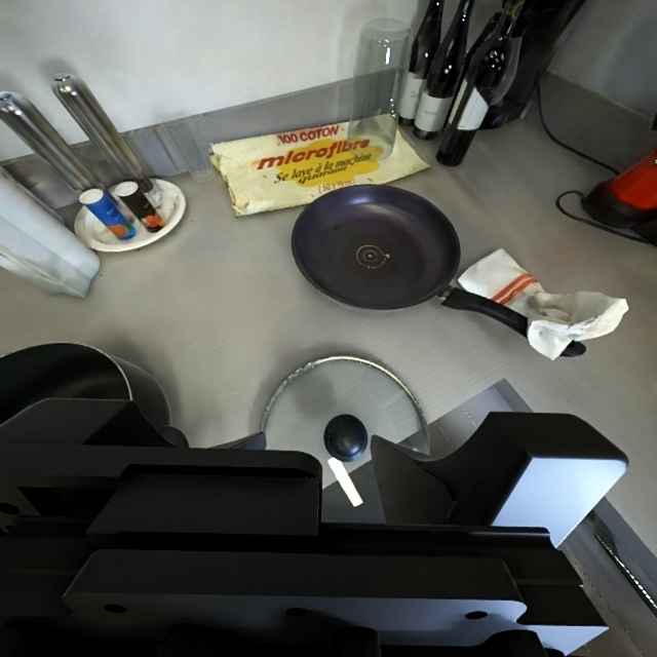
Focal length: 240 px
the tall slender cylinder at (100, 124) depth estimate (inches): 16.7
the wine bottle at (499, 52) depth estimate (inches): 18.0
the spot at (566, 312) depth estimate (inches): 13.4
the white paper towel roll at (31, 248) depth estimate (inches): 15.1
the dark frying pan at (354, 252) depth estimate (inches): 19.8
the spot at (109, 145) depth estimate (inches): 17.7
